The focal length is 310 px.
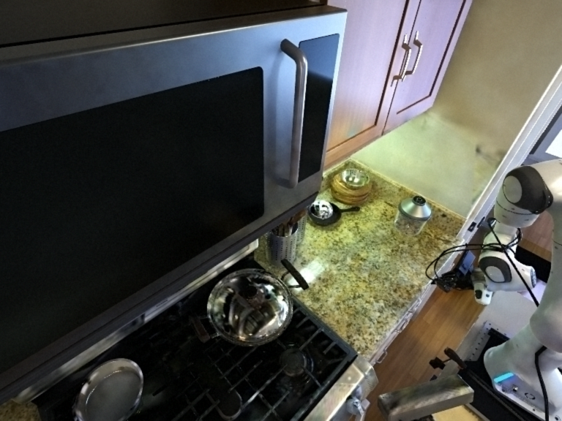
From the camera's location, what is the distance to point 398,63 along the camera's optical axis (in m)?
0.831

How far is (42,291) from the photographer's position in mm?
362

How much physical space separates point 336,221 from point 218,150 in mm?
1038

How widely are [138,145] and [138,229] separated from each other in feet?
0.400

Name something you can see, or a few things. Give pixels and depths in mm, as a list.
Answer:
- small steel pan [117, 387]: 850 mm
- pan lid [235, 303]: 947 mm
- stove knob [351, 402]: 859 mm
- stove grate [298, 307]: 1060 mm
- grey lid [408, 209]: 1296 mm

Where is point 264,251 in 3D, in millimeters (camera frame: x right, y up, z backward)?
(-69, -169, -1276)

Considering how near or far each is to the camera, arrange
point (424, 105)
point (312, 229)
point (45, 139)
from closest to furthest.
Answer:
point (45, 139) → point (424, 105) → point (312, 229)

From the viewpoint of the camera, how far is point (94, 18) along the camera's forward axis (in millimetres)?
357

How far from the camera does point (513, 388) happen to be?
2.891 ft

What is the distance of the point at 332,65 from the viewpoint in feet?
1.714

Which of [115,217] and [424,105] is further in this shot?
[424,105]

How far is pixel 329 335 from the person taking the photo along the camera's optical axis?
0.997 meters

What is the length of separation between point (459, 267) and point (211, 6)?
3.640 feet

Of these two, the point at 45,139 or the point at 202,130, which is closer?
the point at 45,139

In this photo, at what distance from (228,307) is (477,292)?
2.889 ft

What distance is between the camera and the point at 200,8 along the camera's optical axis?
0.431 metres

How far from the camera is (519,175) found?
725 millimetres

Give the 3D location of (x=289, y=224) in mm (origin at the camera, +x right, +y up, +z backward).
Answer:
(32, -51, -1148)
